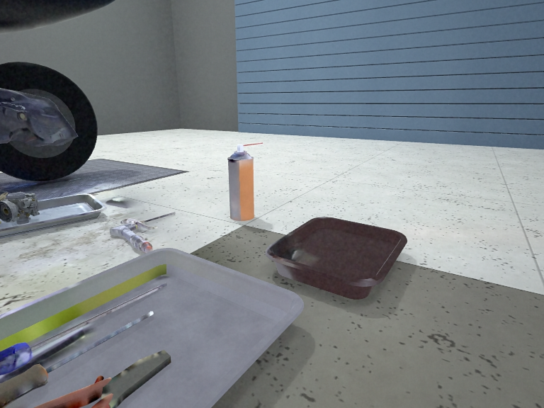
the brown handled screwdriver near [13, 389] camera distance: 31.7 cm.
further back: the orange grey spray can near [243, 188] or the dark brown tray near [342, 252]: The orange grey spray can.
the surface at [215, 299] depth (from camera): 49.5 cm.
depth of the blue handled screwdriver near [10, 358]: 35.3 cm.
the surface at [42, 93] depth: 117.9 cm.
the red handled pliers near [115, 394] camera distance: 32.0 cm.
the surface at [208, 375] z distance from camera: 35.7 cm.
